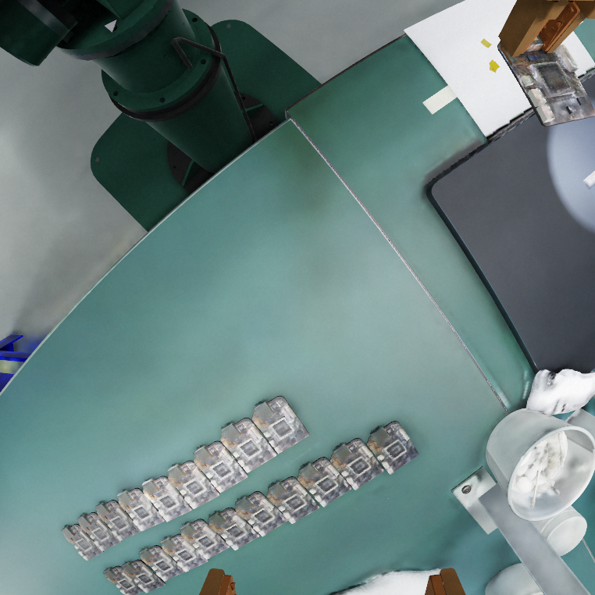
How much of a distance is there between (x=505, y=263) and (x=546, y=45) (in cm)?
23.5

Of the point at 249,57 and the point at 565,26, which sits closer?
the point at 565,26

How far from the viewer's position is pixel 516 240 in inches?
13.49

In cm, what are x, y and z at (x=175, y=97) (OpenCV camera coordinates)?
(-13.5, -21.6, 39.4)

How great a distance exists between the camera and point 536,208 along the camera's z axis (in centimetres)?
33.8

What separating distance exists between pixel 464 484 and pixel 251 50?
0.921m

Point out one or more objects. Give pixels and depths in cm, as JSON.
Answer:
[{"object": "circuit board", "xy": [562, 101], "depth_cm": 14.7}]

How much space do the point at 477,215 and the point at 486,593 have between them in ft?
1.627

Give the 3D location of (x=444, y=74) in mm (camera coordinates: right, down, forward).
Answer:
(139, -220, 339)

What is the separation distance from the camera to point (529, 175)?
0.335 metres

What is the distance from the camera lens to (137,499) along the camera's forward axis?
0.395 m

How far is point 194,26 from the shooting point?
1.256 ft

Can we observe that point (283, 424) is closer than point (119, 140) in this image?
Yes

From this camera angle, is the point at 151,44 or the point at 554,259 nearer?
the point at 151,44

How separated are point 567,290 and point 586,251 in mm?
48

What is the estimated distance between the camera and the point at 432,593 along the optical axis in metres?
0.082

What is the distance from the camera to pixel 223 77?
0.476 metres

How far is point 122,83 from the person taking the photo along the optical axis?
1.190ft
